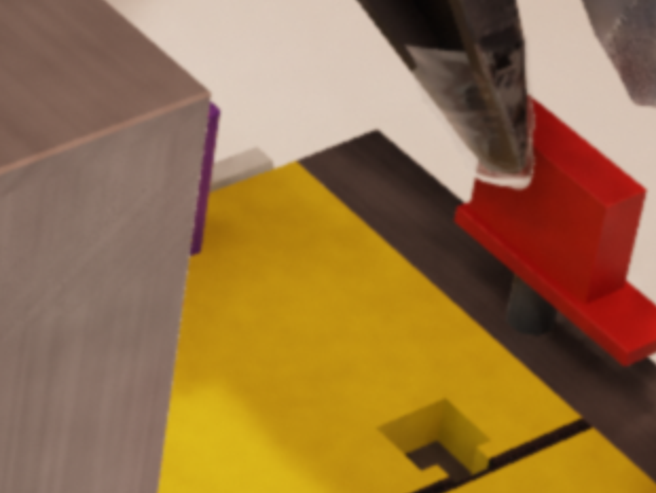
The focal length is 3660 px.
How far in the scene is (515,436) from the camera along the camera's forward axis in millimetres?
509

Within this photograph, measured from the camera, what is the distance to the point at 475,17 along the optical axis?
498 millimetres

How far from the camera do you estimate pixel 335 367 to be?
20.29 inches

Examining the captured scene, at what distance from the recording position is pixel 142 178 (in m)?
0.255

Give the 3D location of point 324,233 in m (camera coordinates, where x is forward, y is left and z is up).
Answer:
(0.539, 0.000, 0.002)

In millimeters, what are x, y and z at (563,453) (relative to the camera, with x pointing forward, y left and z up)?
(507, -33, -29)

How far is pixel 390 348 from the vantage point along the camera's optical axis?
20.48 inches

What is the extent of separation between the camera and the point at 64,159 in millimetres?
248

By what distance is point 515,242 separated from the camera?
0.532m

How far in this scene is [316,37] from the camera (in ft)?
2.216

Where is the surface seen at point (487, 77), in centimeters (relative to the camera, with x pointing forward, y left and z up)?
(50.3, -2.2, 2.3)

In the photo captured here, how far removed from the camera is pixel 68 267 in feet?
0.838

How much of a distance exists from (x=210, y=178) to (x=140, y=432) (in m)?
0.252
